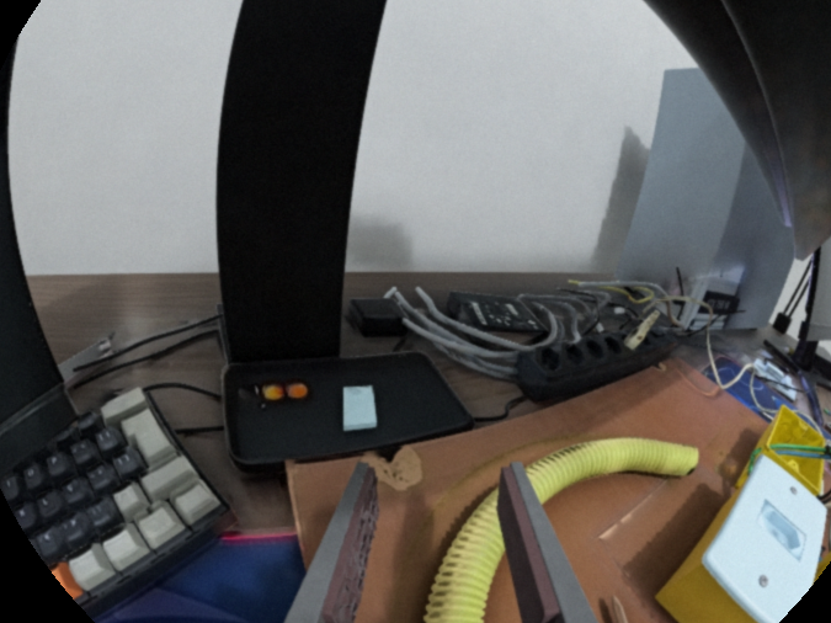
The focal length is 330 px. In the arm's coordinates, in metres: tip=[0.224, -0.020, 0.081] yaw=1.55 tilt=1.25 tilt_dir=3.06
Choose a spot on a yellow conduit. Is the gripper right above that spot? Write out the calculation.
Yellow conduit: at (481, 559)
Where the gripper would land: (411, 558)
Offset right in the picture: about 0.027 m
Offset up in the picture: about -0.007 m
Picture right, in the arm's axes = (cos(yaw), sin(yaw)) = (cos(1.55), sin(1.55)) = (0.021, 1.000)
Picture up, in the arm's axes = (-sin(yaw), cos(yaw)) = (-1.000, 0.021)
Move = offset right * picture right + offset up * picture up = 0.027 * (0.021, 1.000) + (-0.007) * (-1.000, 0.021) = (0.008, 0.027) m
Goal = tip + move = (0.224, -0.020) + (0.008, 0.027) = (0.232, 0.007) m
Distance to move = sqrt(0.008^2 + 0.027^2) = 0.028 m
Lined up (within 0.02 m)? 0.028 >= 0.02, so no
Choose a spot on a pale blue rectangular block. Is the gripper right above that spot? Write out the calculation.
Pale blue rectangular block: at (357, 411)
Where the gripper would land: (411, 558)
Offset right in the picture: about -0.041 m
Offset up in the picture: about 0.094 m
Picture right, in the arm's axes = (cos(yaw), sin(yaw)) = (cos(1.55), sin(1.55)) = (0.021, 1.000)
Picture up, in the arm's axes = (-sin(yaw), cos(yaw)) = (-1.000, 0.021)
Move = offset right * picture right + offset up * picture up = -0.041 * (0.021, 1.000) + 0.094 * (-1.000, 0.021) = (-0.095, -0.039) m
Goal = tip + move = (0.224, -0.020) + (-0.095, -0.039) = (0.129, -0.059) m
Distance to move = sqrt((-0.095)^2 + (-0.039)^2) = 0.103 m
Lined up (within 0.02 m)? 0.103 >= 0.02, so no
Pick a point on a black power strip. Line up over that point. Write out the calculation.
Black power strip: at (581, 358)
Where the gripper would land: (411, 558)
Offset right in the picture: about 0.152 m
Offset up in the picture: about 0.183 m
Picture right, in the arm's axes = (cos(yaw), sin(yaw)) = (cos(1.55), sin(1.55)) = (0.021, 1.000)
Picture up, in the arm's axes = (-sin(yaw), cos(yaw)) = (-1.000, 0.021)
Move = offset right * picture right + offset up * picture up = 0.152 * (0.021, 1.000) + 0.183 * (-1.000, 0.021) = (-0.180, 0.156) m
Goal = tip + move = (0.224, -0.020) + (-0.180, 0.156) = (0.044, 0.136) m
Distance to move = sqrt((-0.180)^2 + 0.156^2) = 0.238 m
Lined up before the move (within 0.02 m)? 0.238 >= 0.02, so no
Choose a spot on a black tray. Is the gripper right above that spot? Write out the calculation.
Black tray: at (256, 421)
Where the gripper would land: (411, 558)
Offset right in the picture: about -0.102 m
Offset up in the picture: about 0.070 m
Picture right, in the arm's axes = (cos(yaw), sin(yaw)) = (cos(1.55), sin(1.55)) = (0.021, 1.000)
Picture up, in the arm's axes = (-sin(yaw), cos(yaw)) = (-1.000, 0.021)
Move = offset right * picture right + offset up * picture up = -0.102 * (0.021, 1.000) + 0.070 * (-1.000, 0.021) = (-0.072, -0.101) m
Goal = tip + move = (0.224, -0.020) + (-0.072, -0.101) = (0.152, -0.121) m
Distance to move = sqrt((-0.072)^2 + (-0.101)^2) = 0.124 m
Lined up (within 0.02 m)? 0.124 >= 0.02, so no
